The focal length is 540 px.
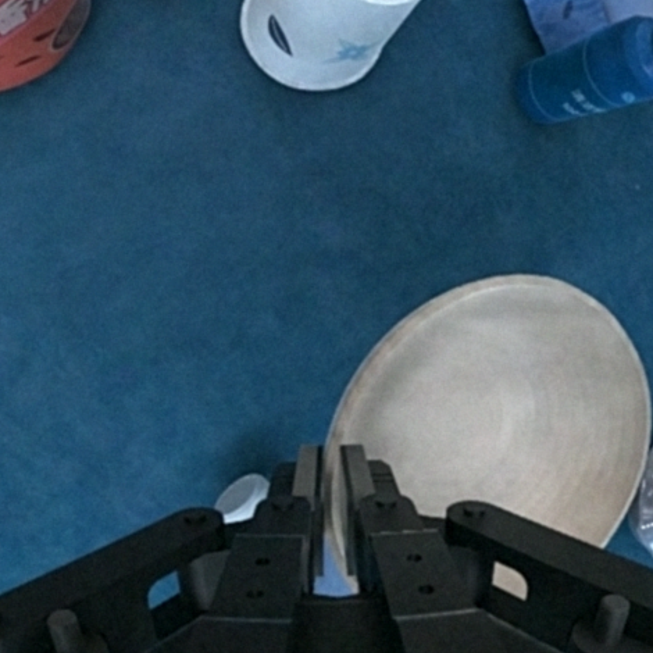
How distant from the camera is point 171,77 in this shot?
238 millimetres

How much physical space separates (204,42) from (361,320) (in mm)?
163

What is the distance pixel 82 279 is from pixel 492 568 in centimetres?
21.5

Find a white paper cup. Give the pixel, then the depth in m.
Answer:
(309, 14), 0.193 m

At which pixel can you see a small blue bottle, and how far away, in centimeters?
[560, 88], 25.3 centimeters

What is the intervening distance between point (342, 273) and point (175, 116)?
114 millimetres

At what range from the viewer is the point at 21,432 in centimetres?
23.7

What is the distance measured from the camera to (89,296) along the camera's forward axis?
24.0cm

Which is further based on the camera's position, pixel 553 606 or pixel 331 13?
pixel 331 13

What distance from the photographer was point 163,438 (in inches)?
10.20

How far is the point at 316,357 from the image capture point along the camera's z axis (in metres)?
0.277

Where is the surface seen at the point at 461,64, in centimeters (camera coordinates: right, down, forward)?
(7.5, -15.0, 27.9)

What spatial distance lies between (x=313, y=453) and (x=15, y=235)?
18.3cm

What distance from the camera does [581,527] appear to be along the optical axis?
0.178 metres

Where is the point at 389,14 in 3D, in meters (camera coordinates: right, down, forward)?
(0.023, -0.121, 0.186)

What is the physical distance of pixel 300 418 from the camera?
27.9cm

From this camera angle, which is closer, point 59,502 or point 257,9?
point 257,9

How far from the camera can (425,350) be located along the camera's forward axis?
0.184 m

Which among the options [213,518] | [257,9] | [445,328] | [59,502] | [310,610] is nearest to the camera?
[310,610]
